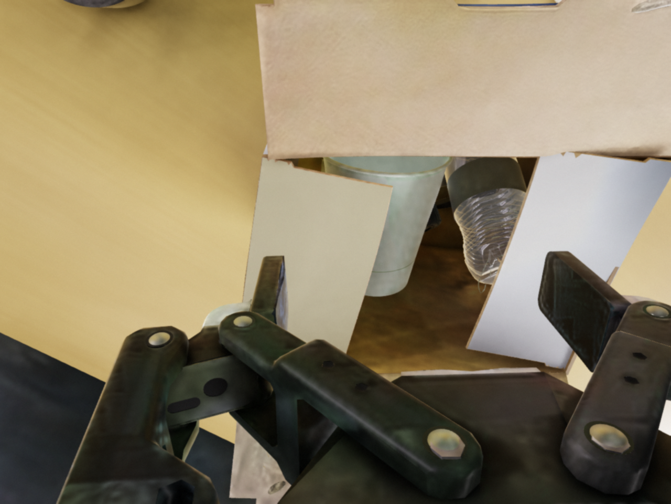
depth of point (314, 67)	23.1 cm.
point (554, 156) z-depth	27.4 cm.
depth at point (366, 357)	36.1 cm.
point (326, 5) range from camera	21.0 cm.
